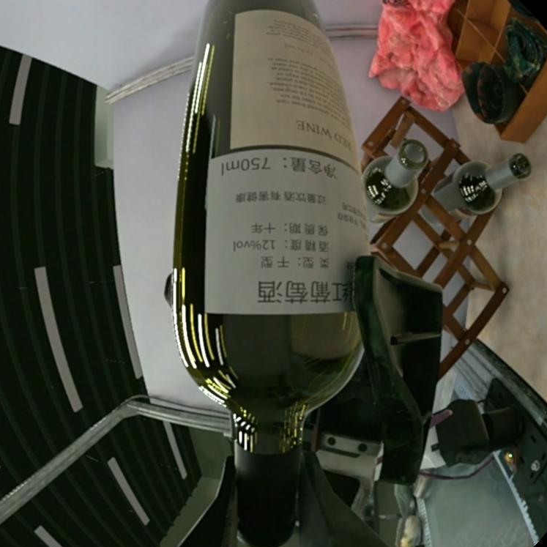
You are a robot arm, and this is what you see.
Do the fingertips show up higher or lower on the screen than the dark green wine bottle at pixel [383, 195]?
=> lower
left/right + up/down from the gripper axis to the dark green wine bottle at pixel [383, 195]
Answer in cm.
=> right 15.2 cm and up 16.9 cm
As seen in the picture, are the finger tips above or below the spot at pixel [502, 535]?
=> above
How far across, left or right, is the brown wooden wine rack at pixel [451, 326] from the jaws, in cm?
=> right 30.8 cm
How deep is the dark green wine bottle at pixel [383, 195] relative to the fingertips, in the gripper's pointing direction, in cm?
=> 19.1 cm
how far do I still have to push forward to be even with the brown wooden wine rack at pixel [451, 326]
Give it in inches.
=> 8.5 in
